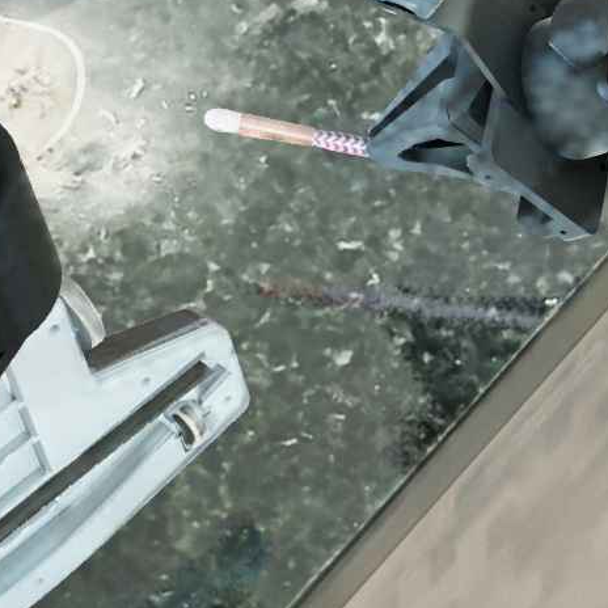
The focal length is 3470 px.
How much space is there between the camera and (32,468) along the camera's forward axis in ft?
4.298

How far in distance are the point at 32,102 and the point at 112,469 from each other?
0.772 ft

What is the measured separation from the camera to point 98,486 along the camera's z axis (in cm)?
134.8

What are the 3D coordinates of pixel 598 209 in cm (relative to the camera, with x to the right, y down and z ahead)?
(11.5, -3.7, 135.8)

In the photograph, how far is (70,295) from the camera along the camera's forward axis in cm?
127.1

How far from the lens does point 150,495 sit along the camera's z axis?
135.7cm

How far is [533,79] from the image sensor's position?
4.369 ft

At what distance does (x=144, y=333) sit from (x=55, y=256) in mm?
244

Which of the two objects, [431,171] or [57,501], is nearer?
[57,501]

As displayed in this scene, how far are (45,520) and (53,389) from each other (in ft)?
0.254

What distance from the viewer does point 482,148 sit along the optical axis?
1.322 meters

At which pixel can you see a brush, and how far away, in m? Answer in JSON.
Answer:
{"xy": [274, 131], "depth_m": 1.428}

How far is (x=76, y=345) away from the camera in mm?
1285

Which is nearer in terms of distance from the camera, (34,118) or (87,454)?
(87,454)

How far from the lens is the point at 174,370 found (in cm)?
133.0

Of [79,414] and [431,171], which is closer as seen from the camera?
[79,414]

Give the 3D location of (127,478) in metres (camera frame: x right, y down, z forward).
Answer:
(-0.068, 0.068, 1.344)

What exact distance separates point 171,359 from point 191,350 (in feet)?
0.034
